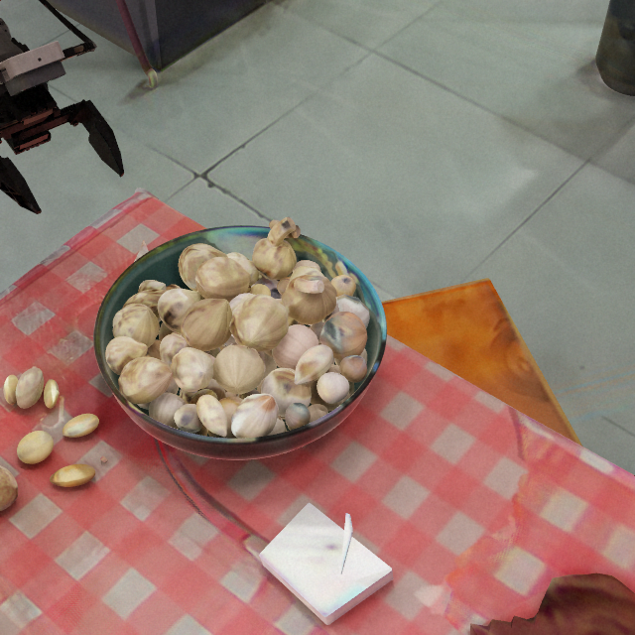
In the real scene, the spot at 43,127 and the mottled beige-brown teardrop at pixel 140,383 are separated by 0.261 m, point to point.
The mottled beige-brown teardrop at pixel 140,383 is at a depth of 0.930 m.
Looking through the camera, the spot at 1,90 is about 0.972 m away.
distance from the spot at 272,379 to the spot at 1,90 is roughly 0.344 m
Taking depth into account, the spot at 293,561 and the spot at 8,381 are 0.324 m apart.
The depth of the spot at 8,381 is 1.037 m.
